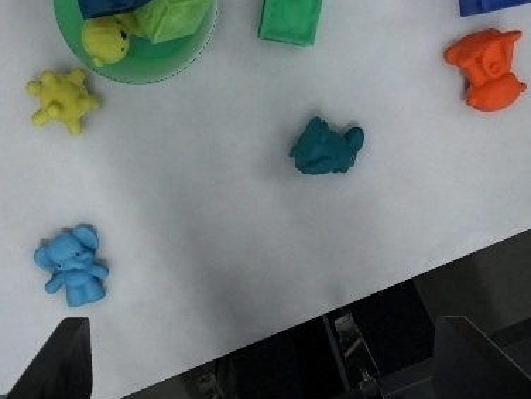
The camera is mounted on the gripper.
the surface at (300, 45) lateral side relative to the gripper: right
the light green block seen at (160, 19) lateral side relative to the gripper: left
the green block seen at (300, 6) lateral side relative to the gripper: right
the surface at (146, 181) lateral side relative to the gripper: left
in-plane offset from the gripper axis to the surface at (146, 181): 4.0 inches to the left, then 1.5 inches down
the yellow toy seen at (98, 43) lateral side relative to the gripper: left
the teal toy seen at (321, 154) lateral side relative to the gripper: right
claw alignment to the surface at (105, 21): 4.8 inches to the left, then 5.0 inches up
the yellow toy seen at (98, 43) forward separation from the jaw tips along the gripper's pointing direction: 13.2 inches
